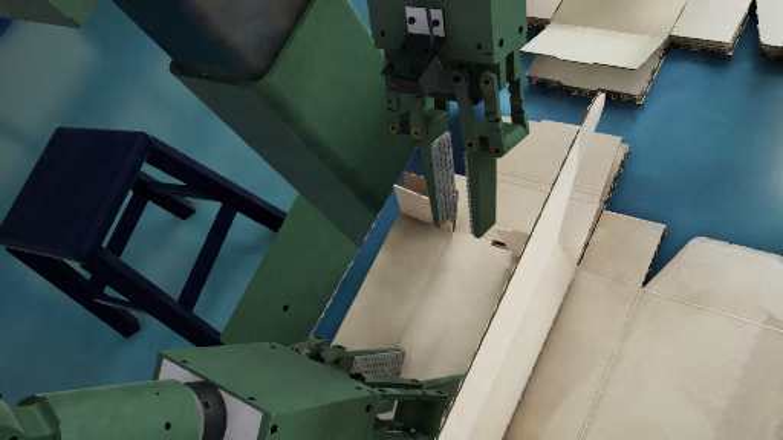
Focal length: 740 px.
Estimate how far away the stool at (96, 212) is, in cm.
147.6
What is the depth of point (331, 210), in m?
0.951
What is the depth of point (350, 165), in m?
0.808
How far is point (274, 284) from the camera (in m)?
1.285
